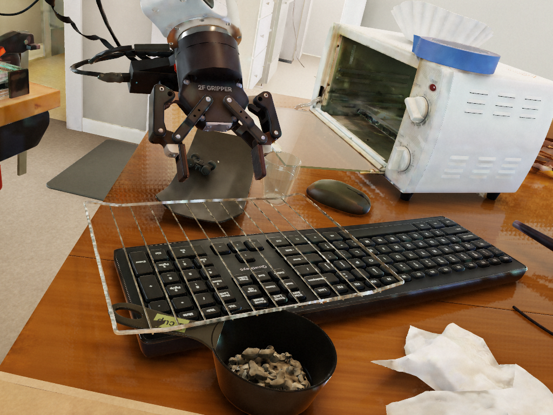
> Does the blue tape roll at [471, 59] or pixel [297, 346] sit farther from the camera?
blue tape roll at [471, 59]
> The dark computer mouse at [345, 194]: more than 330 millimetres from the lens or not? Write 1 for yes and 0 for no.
1
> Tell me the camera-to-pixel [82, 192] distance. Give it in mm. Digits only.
2048
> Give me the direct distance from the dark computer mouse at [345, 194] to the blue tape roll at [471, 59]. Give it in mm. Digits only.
240
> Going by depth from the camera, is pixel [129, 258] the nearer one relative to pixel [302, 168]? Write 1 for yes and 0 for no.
1
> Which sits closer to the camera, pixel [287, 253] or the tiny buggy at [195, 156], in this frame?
pixel [287, 253]
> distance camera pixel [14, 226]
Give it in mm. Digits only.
1759
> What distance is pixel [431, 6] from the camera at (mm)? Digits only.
719
